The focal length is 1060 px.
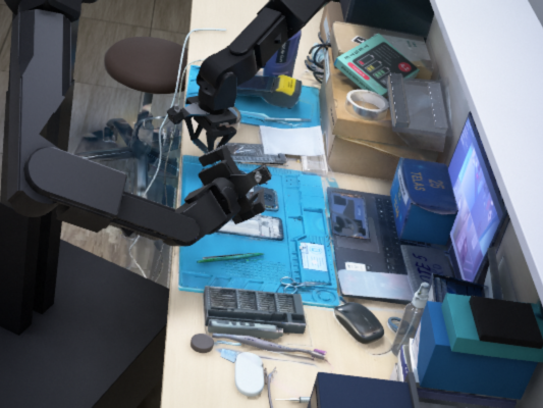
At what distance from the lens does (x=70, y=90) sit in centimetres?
226.0

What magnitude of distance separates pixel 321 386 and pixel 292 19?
87.7cm

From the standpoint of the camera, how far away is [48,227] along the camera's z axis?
2426 millimetres

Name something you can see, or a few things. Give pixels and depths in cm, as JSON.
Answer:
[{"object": "grey plastic container", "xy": [424, 96], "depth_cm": 238.7}, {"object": "laptop", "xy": [473, 162], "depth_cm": 212.6}, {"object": "teal box", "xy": [455, 323], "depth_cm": 164.7}, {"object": "small black box", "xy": [520, 315], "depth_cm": 167.3}, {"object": "blue box", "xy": [432, 364], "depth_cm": 167.0}]

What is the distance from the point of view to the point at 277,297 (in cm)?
194.5

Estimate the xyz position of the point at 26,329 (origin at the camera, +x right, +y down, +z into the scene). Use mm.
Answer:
(-582, 299, 2516)

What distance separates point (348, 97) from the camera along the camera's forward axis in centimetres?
234.0

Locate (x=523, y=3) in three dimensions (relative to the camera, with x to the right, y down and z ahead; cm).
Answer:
(46.2, -36.7, 195.7)

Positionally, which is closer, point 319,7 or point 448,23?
point 448,23

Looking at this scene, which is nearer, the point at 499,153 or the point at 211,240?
the point at 499,153

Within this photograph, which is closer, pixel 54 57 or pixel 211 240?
pixel 54 57

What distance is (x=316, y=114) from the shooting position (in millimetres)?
2578

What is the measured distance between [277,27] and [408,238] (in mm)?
510

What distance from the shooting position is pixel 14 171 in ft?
5.579

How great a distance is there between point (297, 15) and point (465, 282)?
65.1cm

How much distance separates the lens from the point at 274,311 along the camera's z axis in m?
1.914

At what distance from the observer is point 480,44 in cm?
176.7

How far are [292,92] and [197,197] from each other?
2.527ft
